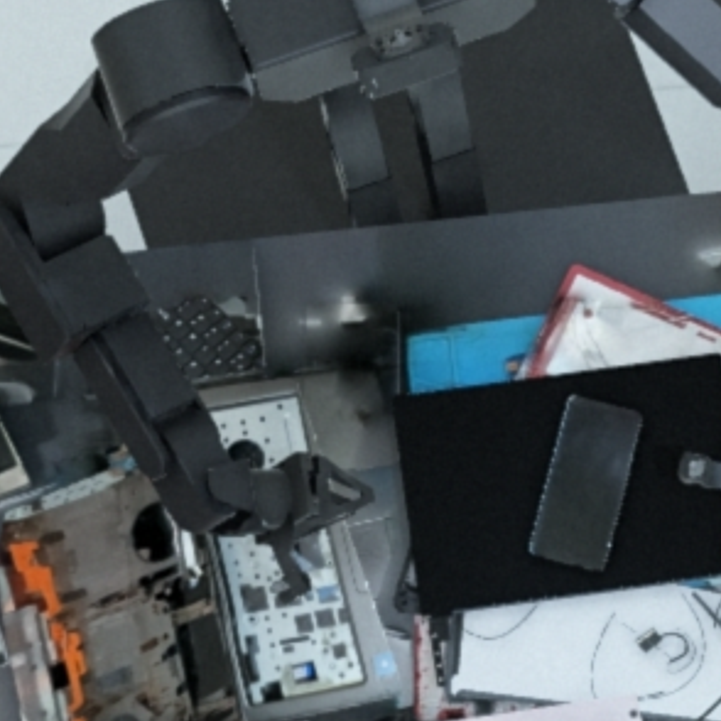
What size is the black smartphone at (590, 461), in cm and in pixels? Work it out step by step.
Real size: about 17.0 cm
Opposite edges: (565, 563), (605, 403)
Size in the image = sqrt((605 - 565)^2 + (563 - 403)^2) = 165 px
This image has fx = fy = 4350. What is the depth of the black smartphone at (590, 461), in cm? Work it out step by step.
Depth = focal length * real size / size in the image = 4350 * 17.0 / 165 = 448.2 cm
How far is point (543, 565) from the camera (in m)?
4.319
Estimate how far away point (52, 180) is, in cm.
408.6
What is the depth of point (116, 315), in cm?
417.4
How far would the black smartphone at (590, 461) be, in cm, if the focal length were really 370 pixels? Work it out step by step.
Depth = focal length * real size / size in the image = 370 * 17.0 / 165 = 38.1 cm
